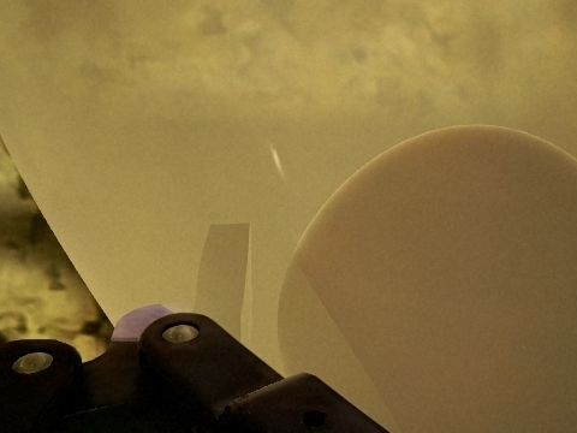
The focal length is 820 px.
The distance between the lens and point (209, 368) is 0.104 meters.
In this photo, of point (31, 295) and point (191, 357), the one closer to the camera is point (191, 357).
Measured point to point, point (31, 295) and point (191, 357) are 0.083 meters apart.
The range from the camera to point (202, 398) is 0.098 meters.
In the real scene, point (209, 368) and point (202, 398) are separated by 0.006 meters, point to point.
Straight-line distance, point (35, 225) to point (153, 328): 0.069 meters.
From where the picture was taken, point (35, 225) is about 0.171 meters away.
